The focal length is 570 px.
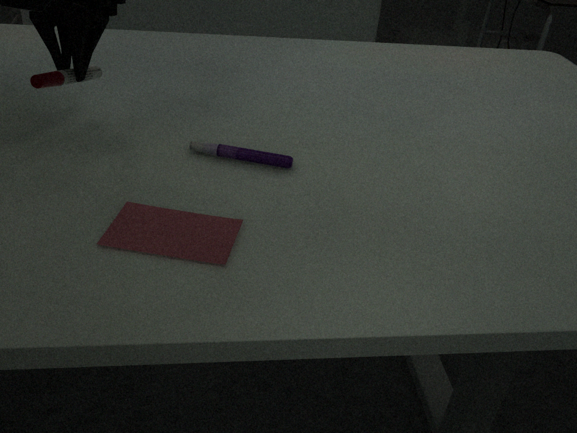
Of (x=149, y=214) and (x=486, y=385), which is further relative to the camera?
(x=486, y=385)

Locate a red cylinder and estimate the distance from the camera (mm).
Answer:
(49, 80), 584 mm

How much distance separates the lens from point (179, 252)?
0.528 m

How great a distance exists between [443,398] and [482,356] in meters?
0.318

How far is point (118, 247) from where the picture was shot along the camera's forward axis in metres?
0.526

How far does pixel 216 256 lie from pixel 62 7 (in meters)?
0.311

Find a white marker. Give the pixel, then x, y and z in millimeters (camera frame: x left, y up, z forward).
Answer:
(68,74), at (242, 157, 623)

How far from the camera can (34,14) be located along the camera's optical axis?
59.1 centimetres

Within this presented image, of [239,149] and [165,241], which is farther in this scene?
[239,149]

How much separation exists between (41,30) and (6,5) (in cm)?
7.9

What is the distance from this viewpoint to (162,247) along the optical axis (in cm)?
53.2

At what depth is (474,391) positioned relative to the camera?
3.673 ft

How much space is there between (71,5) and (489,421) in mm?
1088

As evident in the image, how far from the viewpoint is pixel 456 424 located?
3.926ft

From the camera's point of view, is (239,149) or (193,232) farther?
(239,149)

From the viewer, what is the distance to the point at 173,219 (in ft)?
1.873

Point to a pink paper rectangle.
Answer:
(202,246)

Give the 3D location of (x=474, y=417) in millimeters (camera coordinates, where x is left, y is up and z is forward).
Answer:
(-382, -413, 1166)

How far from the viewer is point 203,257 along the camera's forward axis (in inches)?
20.61

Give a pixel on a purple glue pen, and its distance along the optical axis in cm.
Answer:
(248,157), 67.8 cm

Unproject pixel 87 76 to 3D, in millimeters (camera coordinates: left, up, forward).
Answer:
(238, 164, 668)
